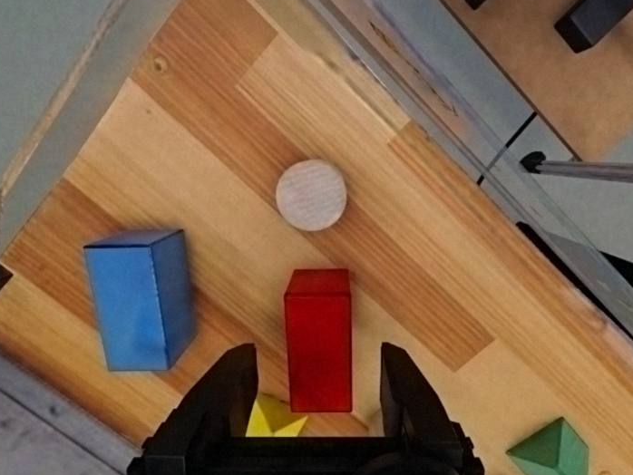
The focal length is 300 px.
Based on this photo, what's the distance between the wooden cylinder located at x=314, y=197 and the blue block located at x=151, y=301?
8.4 cm
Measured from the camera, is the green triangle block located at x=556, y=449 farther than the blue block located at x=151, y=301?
yes
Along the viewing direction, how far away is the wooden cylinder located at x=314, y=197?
11.7 cm
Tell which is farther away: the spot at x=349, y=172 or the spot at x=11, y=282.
the spot at x=11, y=282
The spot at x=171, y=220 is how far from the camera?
15.6 cm
